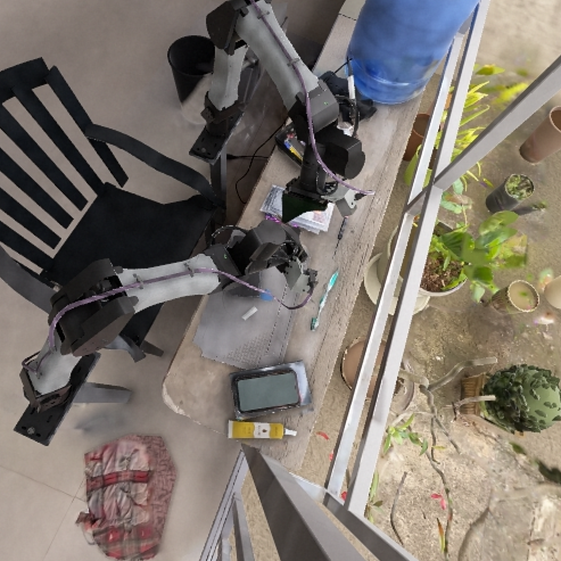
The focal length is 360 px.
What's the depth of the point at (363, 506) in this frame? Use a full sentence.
The estimated depth of the point at (363, 506) from the camera is 582 millimetres.
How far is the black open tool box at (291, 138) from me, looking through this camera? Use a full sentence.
The distance between the lens and the black open tool box at (291, 138) is 1093 millimetres.
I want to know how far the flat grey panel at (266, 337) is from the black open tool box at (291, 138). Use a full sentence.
The estimated distance from the black open tool box at (291, 138) to the flat grey panel at (266, 337) is 608 millimetres.
